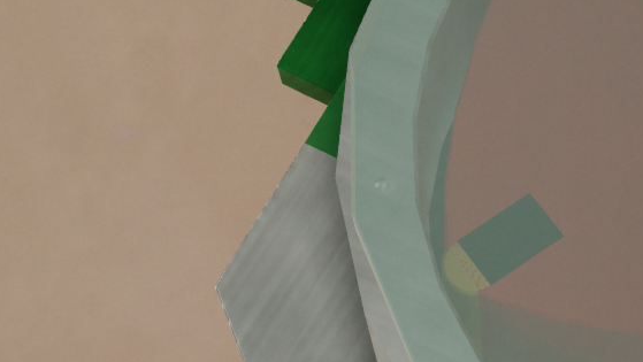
| more distant: the spot at pixel (235, 331) or the spot at pixel (238, 61) | spot at pixel (238, 61) |
| the spot at pixel (305, 300) z-depth (m) | 0.18 |
| camera distance difference the spot at pixel (144, 315) vs the spot at pixel (263, 266) (m) | 0.18 |
